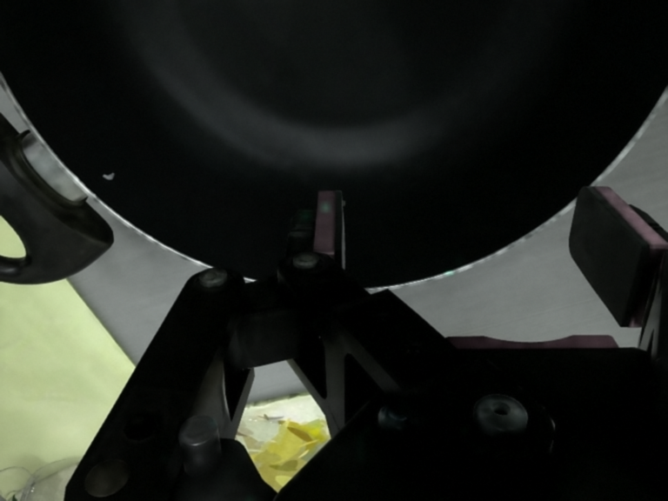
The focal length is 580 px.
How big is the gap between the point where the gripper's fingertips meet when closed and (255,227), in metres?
0.139

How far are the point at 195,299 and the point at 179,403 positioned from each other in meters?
0.027

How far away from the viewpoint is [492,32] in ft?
0.963

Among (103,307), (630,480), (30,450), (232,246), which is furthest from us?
(30,450)

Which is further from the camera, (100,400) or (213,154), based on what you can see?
(100,400)

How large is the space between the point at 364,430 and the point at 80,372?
1.377 ft

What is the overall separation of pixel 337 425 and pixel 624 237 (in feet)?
0.259

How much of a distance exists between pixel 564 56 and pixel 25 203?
24.8 centimetres

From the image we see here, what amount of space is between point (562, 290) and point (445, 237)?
164mm

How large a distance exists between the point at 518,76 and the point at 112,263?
27.4cm

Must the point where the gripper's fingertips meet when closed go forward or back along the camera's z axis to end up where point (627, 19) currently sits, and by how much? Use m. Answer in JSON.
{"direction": "forward", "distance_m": 0.065}

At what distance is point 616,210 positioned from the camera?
0.141 m

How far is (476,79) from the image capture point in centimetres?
30.6

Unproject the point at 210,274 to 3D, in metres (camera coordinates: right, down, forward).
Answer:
(-0.024, 0.005, 0.113)

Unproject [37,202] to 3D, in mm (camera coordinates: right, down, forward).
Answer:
(-119, -19, 235)

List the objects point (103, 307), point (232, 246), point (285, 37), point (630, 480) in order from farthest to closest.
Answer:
point (103, 307)
point (285, 37)
point (232, 246)
point (630, 480)

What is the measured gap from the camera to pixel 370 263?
0.274 m

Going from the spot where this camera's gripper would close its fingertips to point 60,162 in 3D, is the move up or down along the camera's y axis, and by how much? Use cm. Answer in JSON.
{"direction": "up", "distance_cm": 2.2}

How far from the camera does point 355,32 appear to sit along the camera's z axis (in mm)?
294

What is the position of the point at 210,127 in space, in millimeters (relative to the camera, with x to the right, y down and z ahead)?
(-66, -66, 314)

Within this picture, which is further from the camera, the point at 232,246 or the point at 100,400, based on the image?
the point at 100,400

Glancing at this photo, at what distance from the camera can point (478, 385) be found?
0.078 metres

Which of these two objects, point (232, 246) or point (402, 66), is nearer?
point (232, 246)

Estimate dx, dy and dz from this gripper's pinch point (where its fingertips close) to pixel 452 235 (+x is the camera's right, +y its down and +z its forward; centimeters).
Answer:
(2.1, 0.5, 10.2)

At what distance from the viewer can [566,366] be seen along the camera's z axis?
3.68 inches

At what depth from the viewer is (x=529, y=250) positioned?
377mm

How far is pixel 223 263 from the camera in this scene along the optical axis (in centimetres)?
26.1
